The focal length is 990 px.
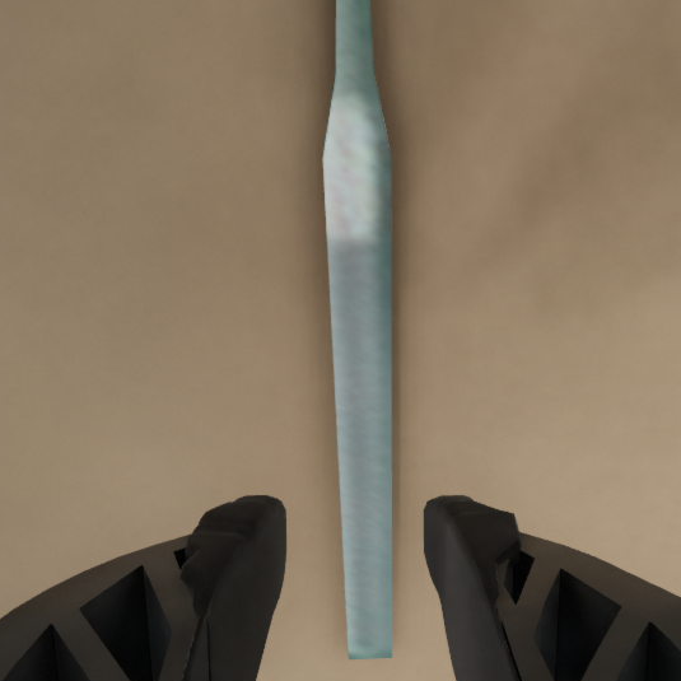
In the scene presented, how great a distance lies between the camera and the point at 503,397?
6.48 inches

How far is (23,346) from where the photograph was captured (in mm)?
160

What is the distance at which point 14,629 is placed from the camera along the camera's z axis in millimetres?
81

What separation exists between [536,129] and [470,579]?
7.5 centimetres

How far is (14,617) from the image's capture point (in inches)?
3.27

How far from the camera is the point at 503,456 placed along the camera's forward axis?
0.170 metres

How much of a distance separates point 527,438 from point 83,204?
0.270 feet

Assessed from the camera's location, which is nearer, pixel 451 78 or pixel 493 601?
pixel 493 601

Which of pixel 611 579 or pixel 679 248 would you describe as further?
pixel 679 248

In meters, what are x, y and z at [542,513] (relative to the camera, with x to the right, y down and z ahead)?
(0.036, 0.031, 0.176)

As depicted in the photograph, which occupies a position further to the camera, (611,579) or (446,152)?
(446,152)

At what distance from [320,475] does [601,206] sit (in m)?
0.066

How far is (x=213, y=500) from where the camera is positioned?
17.4 centimetres

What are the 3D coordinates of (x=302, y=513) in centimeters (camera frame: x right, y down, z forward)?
(-0.7, 3.1, 17.5)

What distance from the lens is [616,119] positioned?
14.3 centimetres

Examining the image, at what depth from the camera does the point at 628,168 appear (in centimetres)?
14.7

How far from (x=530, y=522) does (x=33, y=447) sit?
0.087 metres
